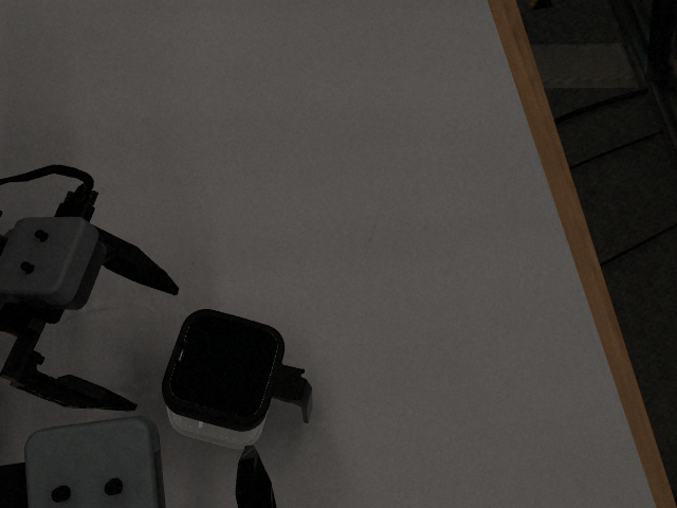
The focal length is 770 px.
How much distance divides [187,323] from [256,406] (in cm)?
7.6

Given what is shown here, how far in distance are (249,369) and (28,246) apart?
0.172m

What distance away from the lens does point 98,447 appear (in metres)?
0.291

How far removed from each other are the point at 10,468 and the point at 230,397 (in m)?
0.225

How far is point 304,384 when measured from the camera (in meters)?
0.536

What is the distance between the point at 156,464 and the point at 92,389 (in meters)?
0.187

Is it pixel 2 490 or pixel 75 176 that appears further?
pixel 75 176

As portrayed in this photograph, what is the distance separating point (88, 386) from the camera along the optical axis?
1.561ft

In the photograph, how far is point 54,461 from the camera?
0.955ft

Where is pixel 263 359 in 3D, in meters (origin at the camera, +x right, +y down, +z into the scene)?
(-0.052, 0.073, 0.532)

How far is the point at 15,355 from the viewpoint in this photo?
449 millimetres

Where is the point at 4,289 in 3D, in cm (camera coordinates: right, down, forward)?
(-18.1, 1.9, 41.6)

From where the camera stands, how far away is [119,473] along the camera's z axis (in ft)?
0.949

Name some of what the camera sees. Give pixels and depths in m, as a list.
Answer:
- clear jar [213,377]: 0.522 m

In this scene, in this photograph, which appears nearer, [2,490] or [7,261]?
[2,490]

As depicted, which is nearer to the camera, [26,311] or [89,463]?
[89,463]

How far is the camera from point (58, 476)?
0.952 ft

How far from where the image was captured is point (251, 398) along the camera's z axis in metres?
0.519
